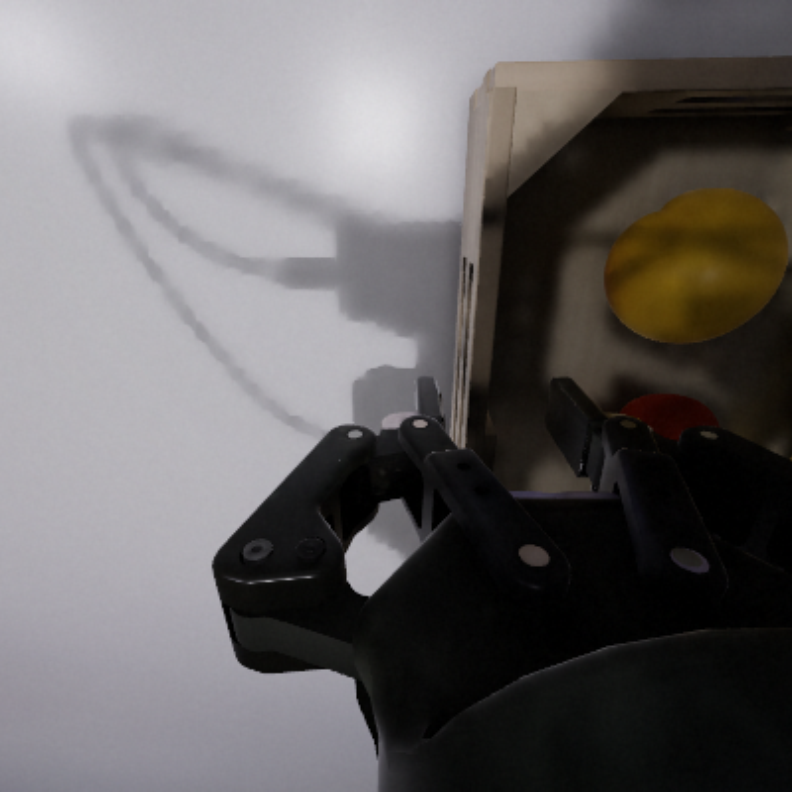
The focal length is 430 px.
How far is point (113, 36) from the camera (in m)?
0.180
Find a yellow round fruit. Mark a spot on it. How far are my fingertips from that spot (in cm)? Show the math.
Where the fingertips would meet: at (490, 396), depth ≈ 17.1 cm
Yellow round fruit: at (729, 244), depth ≈ 15.2 cm
Forward = object depth − fingertip depth = 15.2 − 17.1 = -1.9 cm
Right of the fingertips ≈ 7.9 cm
Down from the fingertips ≈ -5.3 cm
Straight-line distance = √(forward² + right² + down²) = √((-1.9)² + 7.9² + (-5.3)²) = 9.7 cm
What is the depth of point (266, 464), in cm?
26.4
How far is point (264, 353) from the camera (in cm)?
23.5
